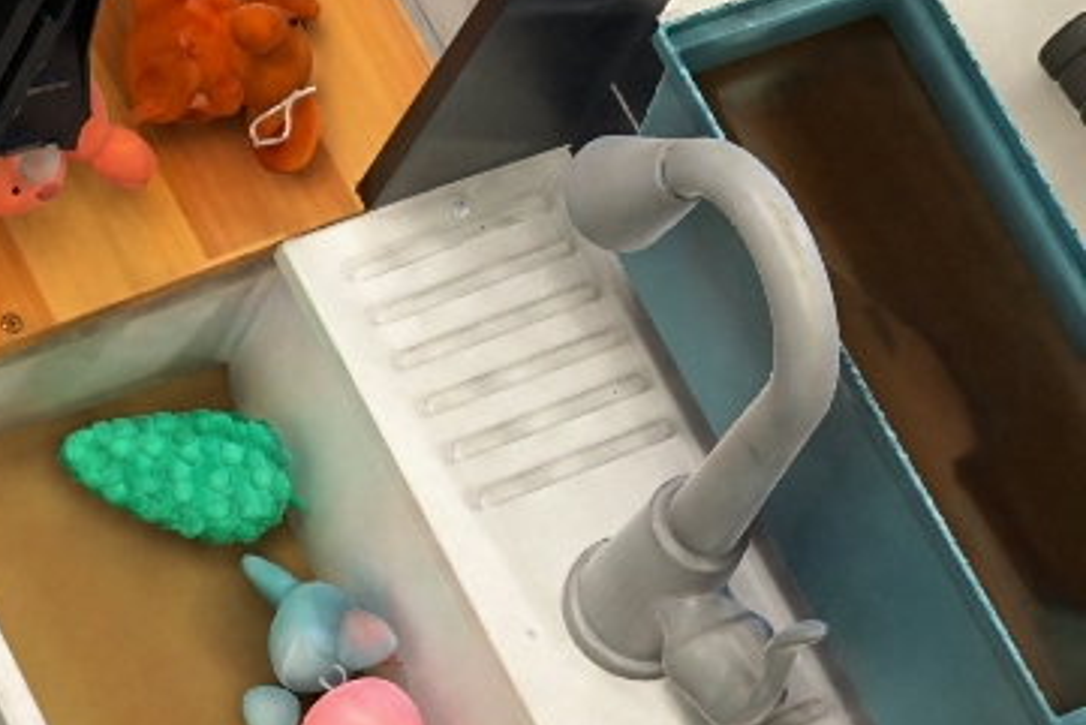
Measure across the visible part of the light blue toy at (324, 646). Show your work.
Real size ≈ 4.5 cm
Edges: (267, 648), (396, 645)
Size in the image = √((396 − 267)² + (648 − 645)²) = 129 px
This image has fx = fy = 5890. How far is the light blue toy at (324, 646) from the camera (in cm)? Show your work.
Depth = focal length × real size ÷ size in the image = 5890 × 4.5 ÷ 129 = 205.5 cm
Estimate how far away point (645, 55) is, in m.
1.970
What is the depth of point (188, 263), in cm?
198.4
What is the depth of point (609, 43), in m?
1.968
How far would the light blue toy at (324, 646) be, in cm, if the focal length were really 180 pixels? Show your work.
Depth = focal length × real size ÷ size in the image = 180 × 4.5 ÷ 129 = 6.3 cm
